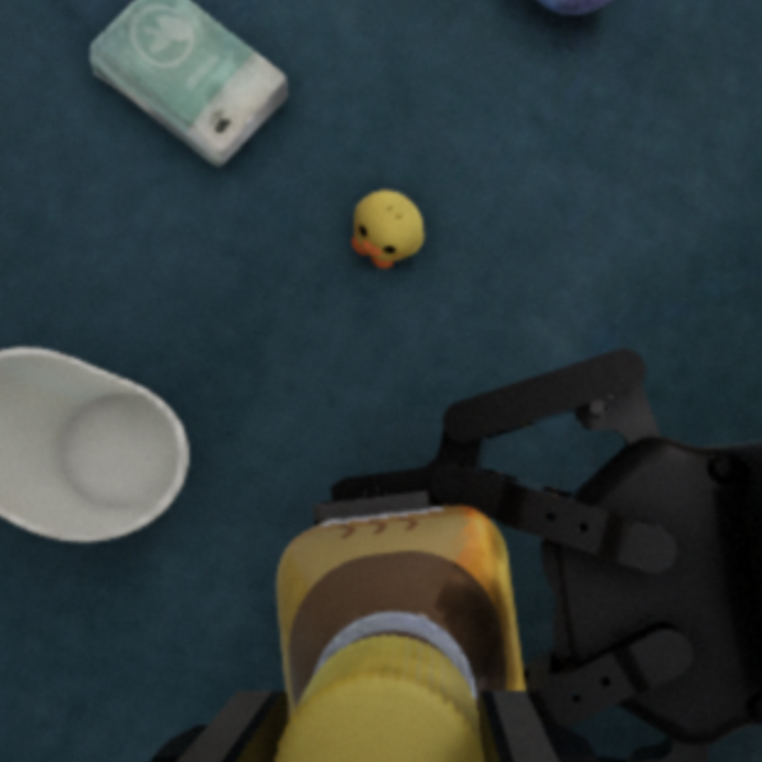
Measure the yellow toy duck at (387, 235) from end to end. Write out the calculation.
Actual size: about 3.7 cm
Opposite edges: (387, 191), (387, 267)
Size in the image = 267 - 191 = 76 px
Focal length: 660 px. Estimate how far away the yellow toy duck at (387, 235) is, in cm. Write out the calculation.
Distance from the camera = focal length * actual size / size in the image = 660 * 3.7 / 76 = 32.1 cm
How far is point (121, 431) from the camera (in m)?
0.291
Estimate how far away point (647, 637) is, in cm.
17.1
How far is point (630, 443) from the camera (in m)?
0.190
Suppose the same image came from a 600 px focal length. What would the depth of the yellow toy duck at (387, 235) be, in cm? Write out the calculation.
Distance from the camera = focal length * actual size / size in the image = 600 * 3.7 / 76 = 29.2 cm
